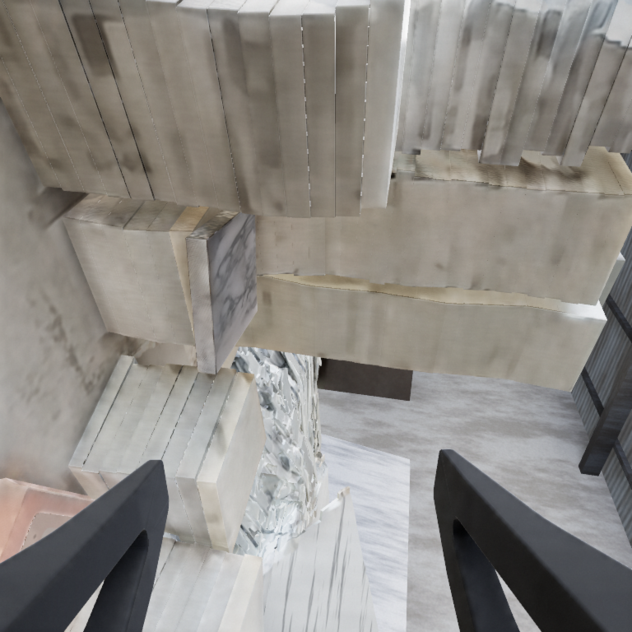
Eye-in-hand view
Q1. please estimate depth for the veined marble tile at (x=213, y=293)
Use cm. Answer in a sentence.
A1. The depth is 31.9 cm.

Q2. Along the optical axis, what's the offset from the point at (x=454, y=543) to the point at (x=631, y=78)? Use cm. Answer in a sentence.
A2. My estimate is 20.9 cm.

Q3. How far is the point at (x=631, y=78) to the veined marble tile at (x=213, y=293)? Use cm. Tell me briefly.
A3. Just about 29.7 cm.

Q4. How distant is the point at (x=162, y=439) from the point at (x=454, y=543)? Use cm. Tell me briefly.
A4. Around 29.9 cm, point to point.

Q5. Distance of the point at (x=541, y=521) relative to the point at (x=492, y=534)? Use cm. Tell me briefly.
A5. Just about 0.8 cm.

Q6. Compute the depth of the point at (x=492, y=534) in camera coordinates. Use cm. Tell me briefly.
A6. About 8.0 cm from the camera.

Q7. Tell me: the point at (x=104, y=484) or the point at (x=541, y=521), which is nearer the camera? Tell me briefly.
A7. Looks like the point at (x=541, y=521).

